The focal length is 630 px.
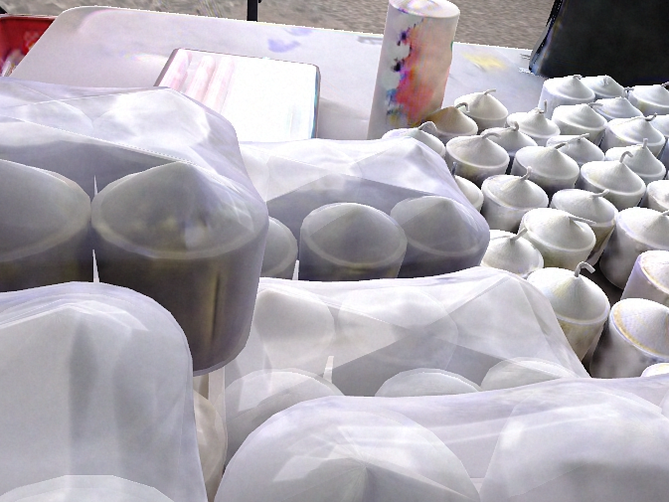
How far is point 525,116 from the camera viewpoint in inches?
16.82

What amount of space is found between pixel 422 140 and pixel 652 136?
16.8cm

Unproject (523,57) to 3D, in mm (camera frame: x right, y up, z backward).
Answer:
(188, 193, -624)

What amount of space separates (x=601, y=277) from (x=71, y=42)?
44.4 cm

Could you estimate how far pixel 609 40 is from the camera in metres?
0.556

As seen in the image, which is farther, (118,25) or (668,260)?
(118,25)

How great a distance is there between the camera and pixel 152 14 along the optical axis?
0.593m

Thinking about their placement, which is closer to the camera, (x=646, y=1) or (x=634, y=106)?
(x=634, y=106)

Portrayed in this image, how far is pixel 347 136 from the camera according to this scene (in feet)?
1.478

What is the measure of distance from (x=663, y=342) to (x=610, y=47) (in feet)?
1.275

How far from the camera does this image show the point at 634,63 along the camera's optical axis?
22.07 inches

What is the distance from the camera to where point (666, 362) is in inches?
10.11

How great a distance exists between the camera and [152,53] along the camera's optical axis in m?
0.524

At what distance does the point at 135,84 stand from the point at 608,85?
0.359 meters

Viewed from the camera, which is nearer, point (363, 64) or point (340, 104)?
point (340, 104)

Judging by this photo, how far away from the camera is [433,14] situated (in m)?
0.369

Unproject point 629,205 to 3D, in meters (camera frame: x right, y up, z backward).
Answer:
(0.172, 0.027, -0.363)
